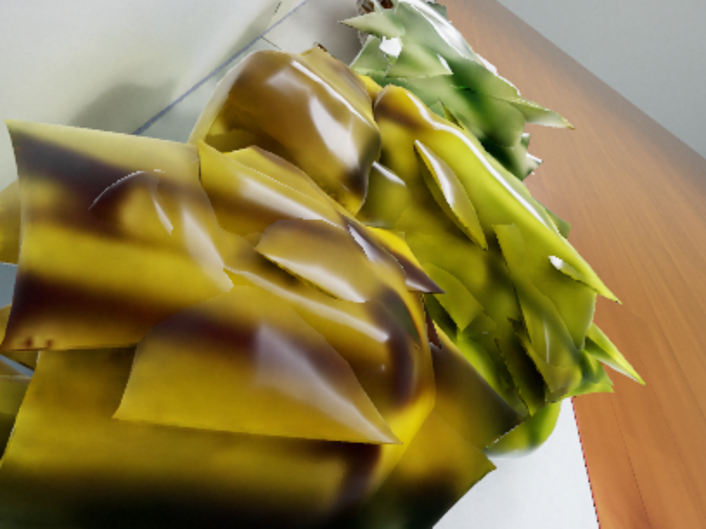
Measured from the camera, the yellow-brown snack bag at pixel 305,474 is fourteen centimetres away.
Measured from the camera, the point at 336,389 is twelve centimetres away.
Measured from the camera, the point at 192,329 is twelve centimetres away.
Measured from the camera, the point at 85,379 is twelve centimetres away.
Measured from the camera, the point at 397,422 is fifteen centimetres away.
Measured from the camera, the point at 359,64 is fifty centimetres away.
